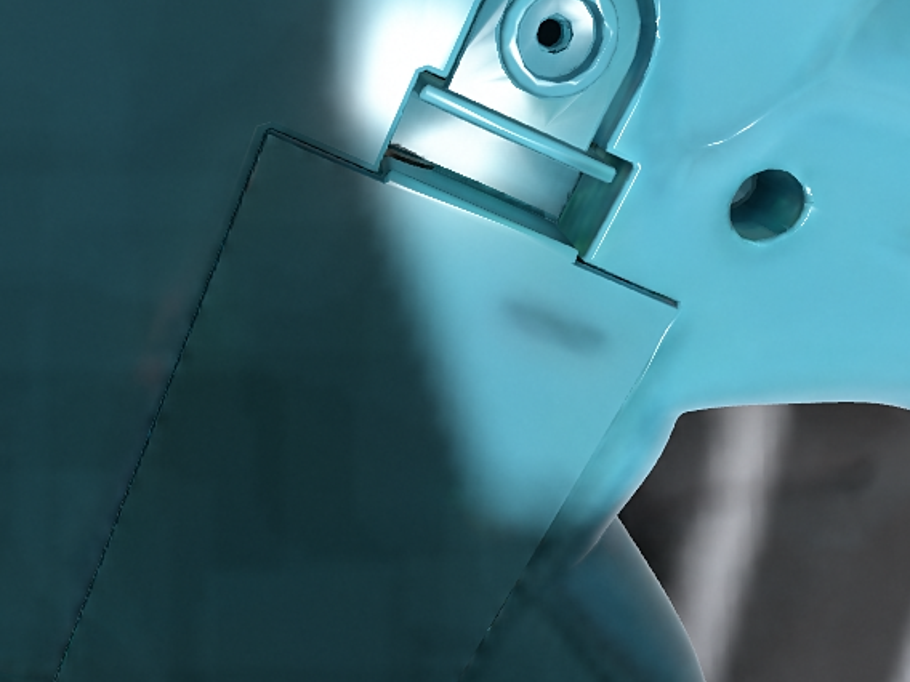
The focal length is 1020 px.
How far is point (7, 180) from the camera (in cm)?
6.6
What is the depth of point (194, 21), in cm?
6.2
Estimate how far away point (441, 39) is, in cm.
6.2
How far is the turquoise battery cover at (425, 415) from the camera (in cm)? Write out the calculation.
Actual size ≈ 3.0 cm
Opposite edges: (192, 326), (579, 475)
Size in the image = √((579 - 192)² + (475 - 326)²) = 415 px
Depth = focal length × actual size / size in the image = 1020 × 3.0 / 415 = 7.4 cm
